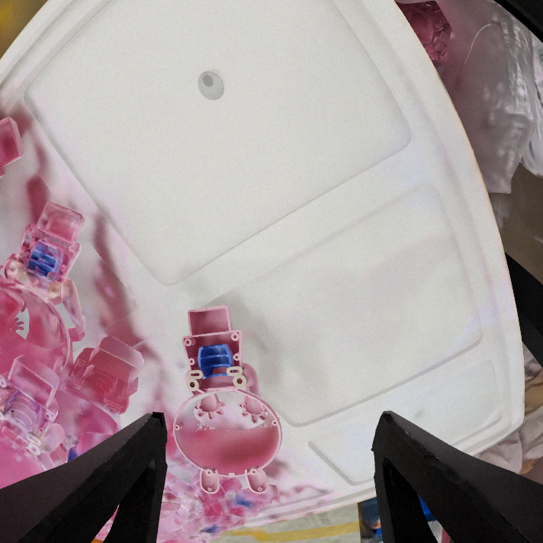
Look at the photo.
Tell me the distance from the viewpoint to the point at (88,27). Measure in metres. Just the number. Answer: 0.121
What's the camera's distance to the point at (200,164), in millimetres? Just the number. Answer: 153
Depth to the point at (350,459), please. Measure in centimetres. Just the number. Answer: 25.6
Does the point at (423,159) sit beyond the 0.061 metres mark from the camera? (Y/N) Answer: Y
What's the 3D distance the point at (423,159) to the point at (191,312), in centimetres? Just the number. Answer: 14.0
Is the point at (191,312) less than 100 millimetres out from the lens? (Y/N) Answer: N
